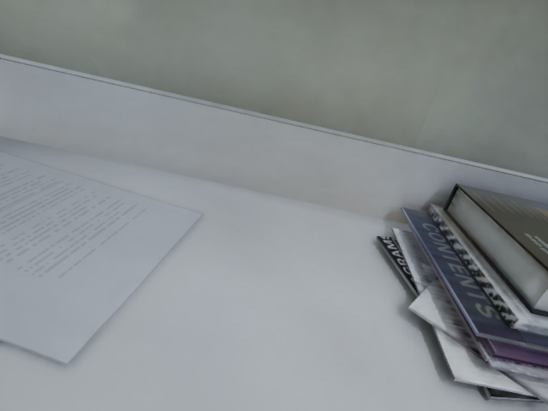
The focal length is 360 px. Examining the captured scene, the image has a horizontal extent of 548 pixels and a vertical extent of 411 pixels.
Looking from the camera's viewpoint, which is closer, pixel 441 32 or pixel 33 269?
pixel 33 269

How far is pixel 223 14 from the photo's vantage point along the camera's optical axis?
16.36 inches

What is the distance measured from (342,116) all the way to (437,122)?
122 millimetres

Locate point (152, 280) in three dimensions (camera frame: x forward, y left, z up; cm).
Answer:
(30.9, 10.5, -6.5)

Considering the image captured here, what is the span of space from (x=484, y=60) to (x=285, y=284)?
0.353 metres

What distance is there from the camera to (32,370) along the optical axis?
0.724ft

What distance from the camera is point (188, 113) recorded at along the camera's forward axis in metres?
0.453

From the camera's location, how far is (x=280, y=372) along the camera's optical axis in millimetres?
256

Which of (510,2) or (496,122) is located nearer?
(510,2)

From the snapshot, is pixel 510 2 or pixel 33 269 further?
pixel 510 2

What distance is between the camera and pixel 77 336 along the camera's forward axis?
0.799ft

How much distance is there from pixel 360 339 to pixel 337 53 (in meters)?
0.321

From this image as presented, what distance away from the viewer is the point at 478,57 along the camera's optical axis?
0.421 metres

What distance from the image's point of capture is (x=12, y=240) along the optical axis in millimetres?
312

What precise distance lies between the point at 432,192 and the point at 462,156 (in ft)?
0.200

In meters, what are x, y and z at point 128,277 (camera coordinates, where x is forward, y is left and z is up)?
(0.302, 0.123, -0.061)

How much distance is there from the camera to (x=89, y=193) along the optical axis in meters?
0.401
